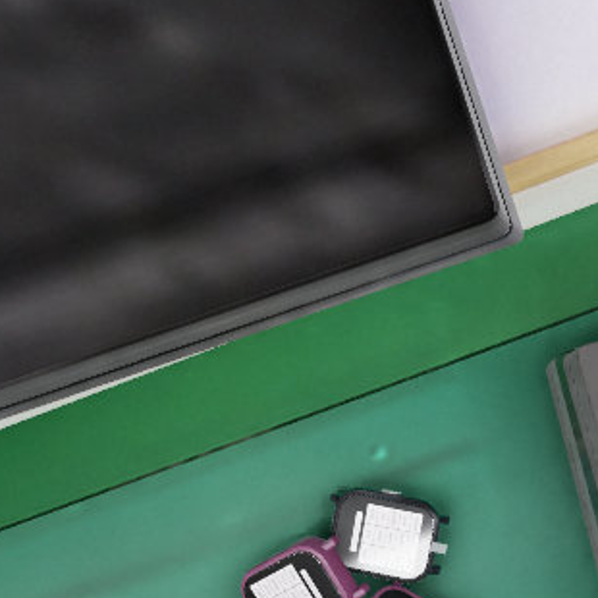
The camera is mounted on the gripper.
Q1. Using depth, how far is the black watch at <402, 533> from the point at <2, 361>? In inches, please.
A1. 10.7 in

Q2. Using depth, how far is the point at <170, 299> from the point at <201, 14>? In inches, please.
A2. 1.0 in

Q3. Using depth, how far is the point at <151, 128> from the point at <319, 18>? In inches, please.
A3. 0.7 in

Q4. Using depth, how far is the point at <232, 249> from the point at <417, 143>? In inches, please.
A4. 0.8 in

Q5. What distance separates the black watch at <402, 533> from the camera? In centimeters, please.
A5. 31.5 cm

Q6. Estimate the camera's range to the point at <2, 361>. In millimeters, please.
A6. 73 mm

